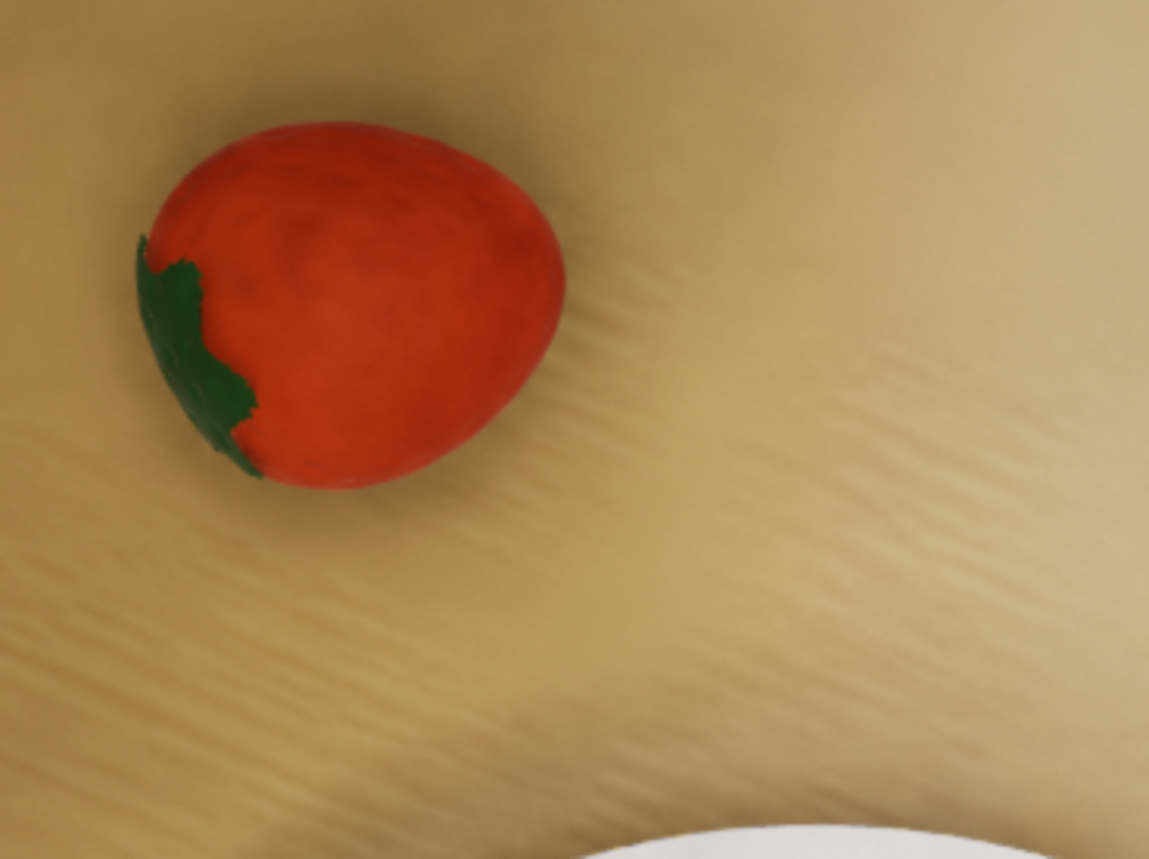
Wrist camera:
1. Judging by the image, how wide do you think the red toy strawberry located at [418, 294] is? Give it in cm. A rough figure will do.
Close to 5 centimetres.
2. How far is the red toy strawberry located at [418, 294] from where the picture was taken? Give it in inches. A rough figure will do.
Somewhere near 8 inches.
